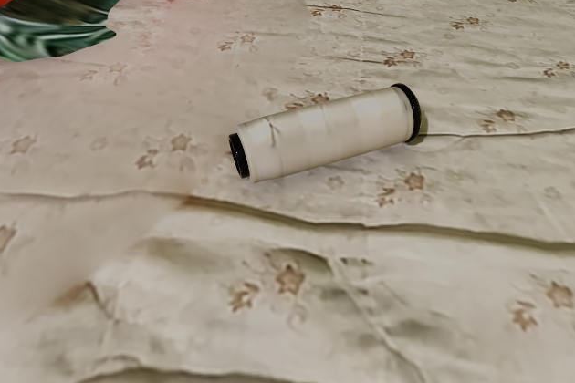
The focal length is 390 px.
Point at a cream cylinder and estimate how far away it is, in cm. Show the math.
Position in the image: (281, 151)
Edges: (232, 156), (420, 109)
Size in pixels = sqrt((420 - 232)^2 + (156 - 109)^2) = 194 px
Real size ≈ 12.2 cm
Depth = focal length * real size / size in pixels = 390 * 12.2 / 194 = 24.5 cm
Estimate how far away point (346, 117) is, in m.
0.240
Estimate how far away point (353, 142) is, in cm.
24.4
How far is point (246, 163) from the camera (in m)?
0.226
